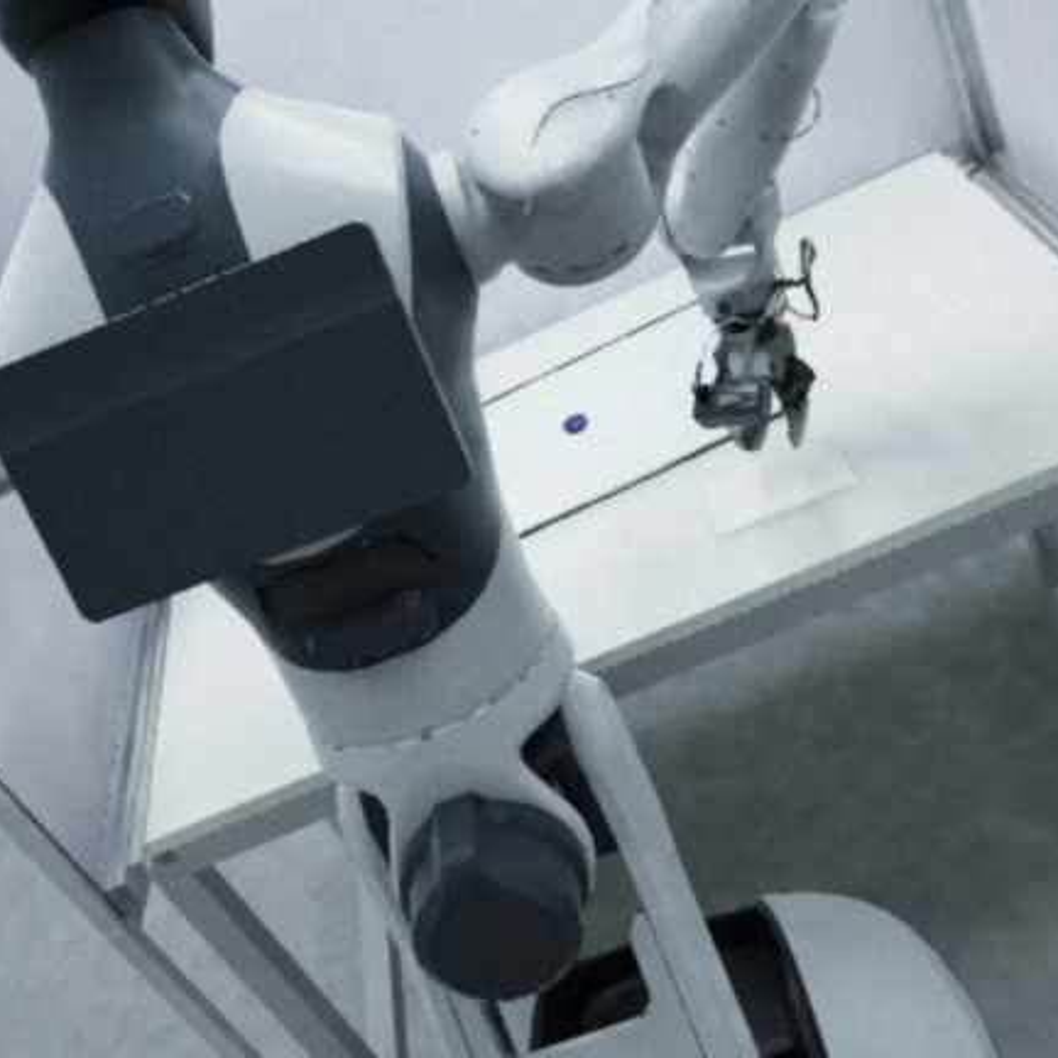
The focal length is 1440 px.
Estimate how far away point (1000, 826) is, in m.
1.917
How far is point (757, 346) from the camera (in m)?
1.355
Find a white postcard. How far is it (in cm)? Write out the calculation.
Pixel: (809, 464)
Edge pixels: (710, 509), (842, 457)
Apparent size = √((842 - 710)² + (509 - 457)²) = 142 px
True size ≈ 14.0 cm
Distance from the camera = focal length × true size / apparent size = 1440 × 14.0 / 142 = 142.0 cm
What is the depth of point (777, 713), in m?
2.229
